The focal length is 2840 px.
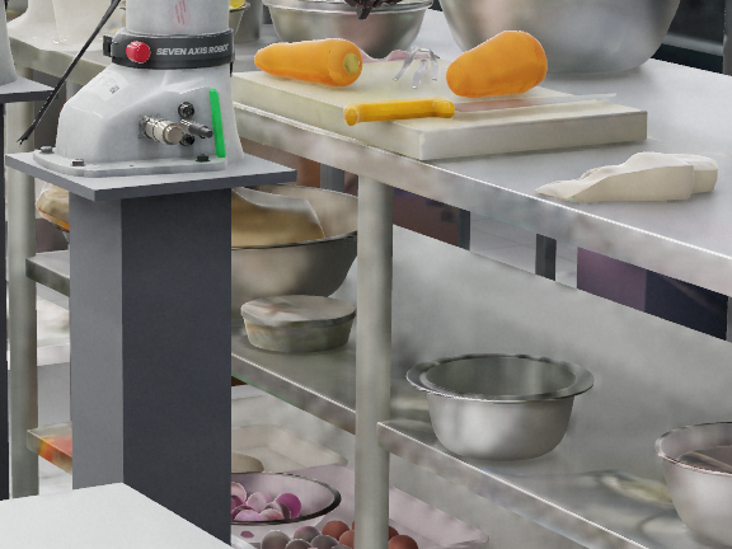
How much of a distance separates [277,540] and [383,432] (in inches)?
14.29

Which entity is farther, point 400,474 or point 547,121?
point 400,474

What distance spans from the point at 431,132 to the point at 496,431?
1.114 feet

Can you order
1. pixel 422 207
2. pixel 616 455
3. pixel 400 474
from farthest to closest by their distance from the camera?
1. pixel 422 207
2. pixel 400 474
3. pixel 616 455

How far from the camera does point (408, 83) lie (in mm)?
3406

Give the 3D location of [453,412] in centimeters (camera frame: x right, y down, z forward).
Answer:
(9.7, 15.3, 315.6)

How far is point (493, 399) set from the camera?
311.0 cm

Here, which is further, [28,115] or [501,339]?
[28,115]

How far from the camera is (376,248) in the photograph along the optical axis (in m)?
3.28

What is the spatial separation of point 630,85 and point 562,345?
348 millimetres

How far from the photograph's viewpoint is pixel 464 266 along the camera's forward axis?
4.16m

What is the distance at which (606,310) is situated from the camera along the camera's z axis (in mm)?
3891

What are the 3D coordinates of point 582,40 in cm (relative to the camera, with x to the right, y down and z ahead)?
(28.0, -30.3, 367.4)

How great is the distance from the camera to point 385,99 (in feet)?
10.77

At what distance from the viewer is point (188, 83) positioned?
3.00m

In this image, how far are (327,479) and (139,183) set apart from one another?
108.3 cm

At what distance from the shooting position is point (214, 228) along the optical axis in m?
3.03
